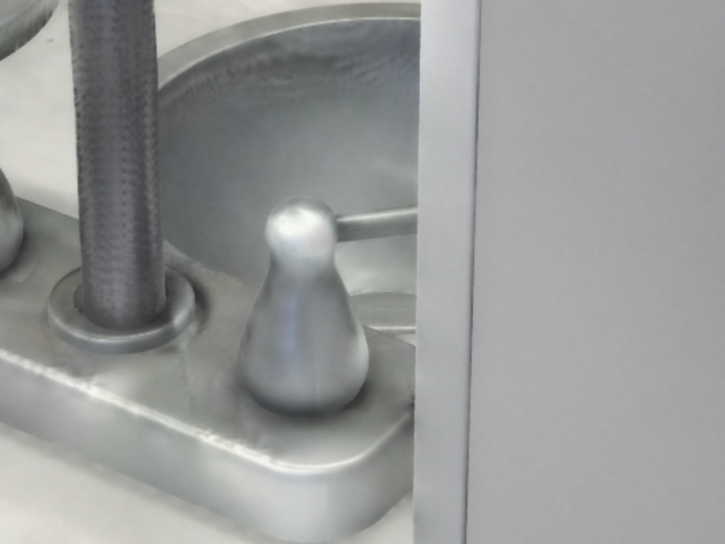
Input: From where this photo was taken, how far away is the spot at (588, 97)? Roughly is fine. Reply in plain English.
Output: Roughly 0.48 m.
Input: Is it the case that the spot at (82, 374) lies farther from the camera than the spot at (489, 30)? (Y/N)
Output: Y
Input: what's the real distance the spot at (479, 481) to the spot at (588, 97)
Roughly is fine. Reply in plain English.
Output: About 0.09 m, straight-line.
